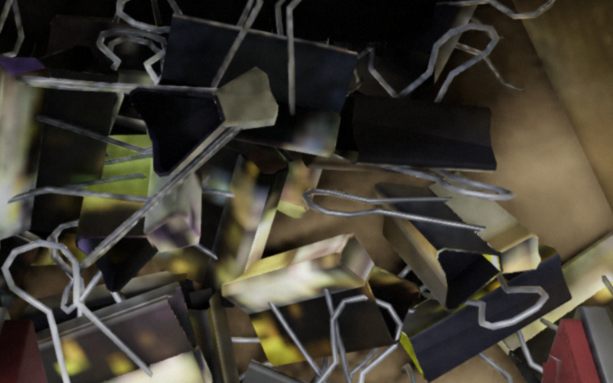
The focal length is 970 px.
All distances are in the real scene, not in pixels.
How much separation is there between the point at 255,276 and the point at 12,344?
122 millimetres

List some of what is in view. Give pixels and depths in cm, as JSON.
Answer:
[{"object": "binder clip", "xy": [302, 84], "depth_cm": 21.6}]

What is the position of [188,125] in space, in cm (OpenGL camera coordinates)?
(-2.2, 1.2, -18.0)

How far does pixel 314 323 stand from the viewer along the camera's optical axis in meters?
0.226

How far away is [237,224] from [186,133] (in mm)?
51

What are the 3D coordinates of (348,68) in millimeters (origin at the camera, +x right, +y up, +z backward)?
(9, 27, -214)

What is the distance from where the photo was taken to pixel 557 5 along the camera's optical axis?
24.4 centimetres

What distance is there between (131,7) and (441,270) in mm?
101

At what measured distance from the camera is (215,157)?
22.3 cm

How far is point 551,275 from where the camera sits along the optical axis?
0.777 feet

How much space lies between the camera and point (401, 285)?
0.730ft

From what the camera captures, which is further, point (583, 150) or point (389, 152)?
point (583, 150)

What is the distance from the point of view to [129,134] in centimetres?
24.3

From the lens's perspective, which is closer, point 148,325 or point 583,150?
point 148,325

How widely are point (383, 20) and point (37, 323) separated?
0.114 m

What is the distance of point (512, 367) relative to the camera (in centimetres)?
25.3

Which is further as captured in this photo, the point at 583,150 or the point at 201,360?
the point at 583,150

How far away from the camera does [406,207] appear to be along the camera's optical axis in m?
0.236
